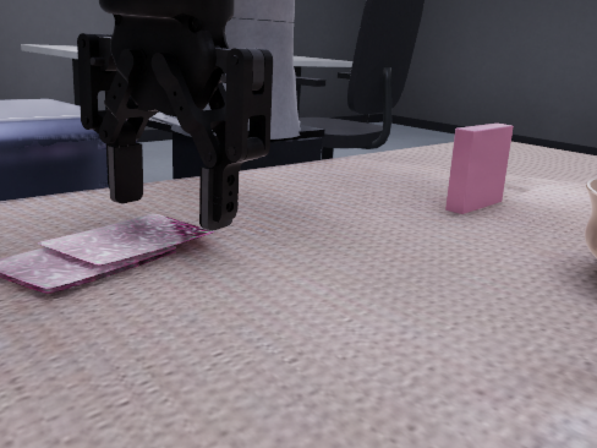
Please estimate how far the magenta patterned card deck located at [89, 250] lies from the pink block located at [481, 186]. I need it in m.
0.307
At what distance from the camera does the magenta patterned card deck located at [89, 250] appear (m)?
0.359
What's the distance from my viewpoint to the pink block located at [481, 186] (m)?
0.509
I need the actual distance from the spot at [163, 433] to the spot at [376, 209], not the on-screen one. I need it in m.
0.319
